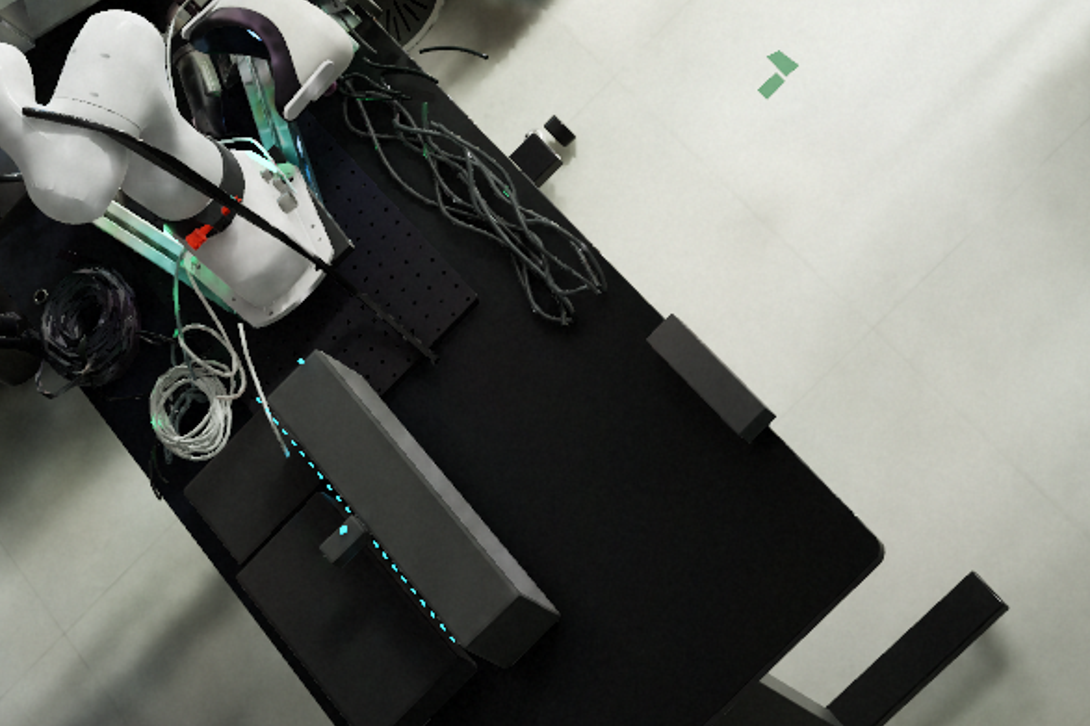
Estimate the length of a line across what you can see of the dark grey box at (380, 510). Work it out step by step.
Actual size ≈ 43.1 cm
Endpoints: (278, 388), (510, 666)
Apparent size = √((510 − 278)² + (666 − 388)²) = 362 px
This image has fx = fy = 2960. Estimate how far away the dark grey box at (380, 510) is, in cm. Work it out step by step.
Distance = focal length × actual size / apparent size = 2960 × 43.1 / 362 = 352.4 cm
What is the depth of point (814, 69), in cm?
425.1
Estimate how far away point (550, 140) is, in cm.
445.0
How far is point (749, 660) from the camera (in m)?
3.20
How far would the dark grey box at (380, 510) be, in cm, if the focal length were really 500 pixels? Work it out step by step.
Distance = focal length × actual size / apparent size = 500 × 43.1 / 362 = 59.5 cm
